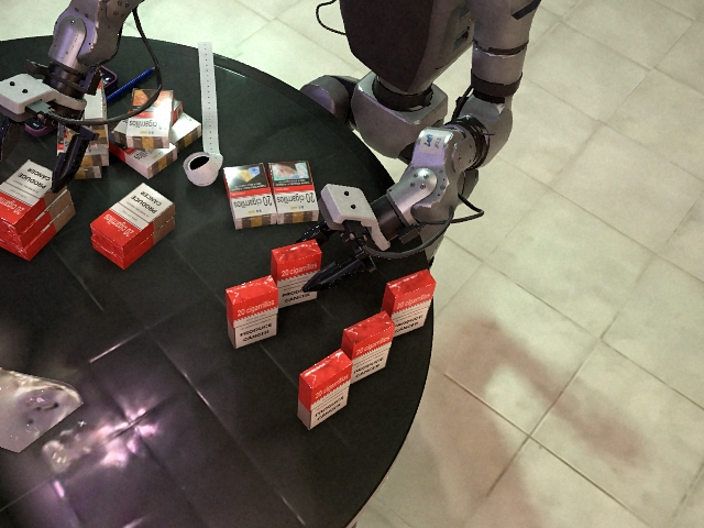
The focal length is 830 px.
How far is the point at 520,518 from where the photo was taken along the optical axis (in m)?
1.684

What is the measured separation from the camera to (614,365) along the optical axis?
1910mm

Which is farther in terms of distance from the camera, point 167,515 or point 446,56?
point 446,56

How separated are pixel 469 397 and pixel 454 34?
3.163 ft

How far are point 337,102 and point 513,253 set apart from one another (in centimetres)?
88.3

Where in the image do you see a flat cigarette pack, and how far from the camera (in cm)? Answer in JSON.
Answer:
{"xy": [254, 183], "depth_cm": 112.3}

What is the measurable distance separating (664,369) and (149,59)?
1332 millimetres

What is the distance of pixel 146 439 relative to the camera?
91.4 centimetres

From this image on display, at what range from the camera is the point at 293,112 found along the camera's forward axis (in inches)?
49.06

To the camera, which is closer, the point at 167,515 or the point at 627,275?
the point at 167,515

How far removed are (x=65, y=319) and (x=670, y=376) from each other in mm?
1418

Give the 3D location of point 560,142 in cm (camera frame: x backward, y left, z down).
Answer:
(-231.3, -57.9, -33.7)

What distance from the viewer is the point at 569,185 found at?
2.222 metres

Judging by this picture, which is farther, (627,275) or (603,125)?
(603,125)

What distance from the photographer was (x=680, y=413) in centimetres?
185.3

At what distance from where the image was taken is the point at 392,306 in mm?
966

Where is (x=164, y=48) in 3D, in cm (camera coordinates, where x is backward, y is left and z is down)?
(-130.4, 29.4, -33.7)

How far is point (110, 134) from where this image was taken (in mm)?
1151
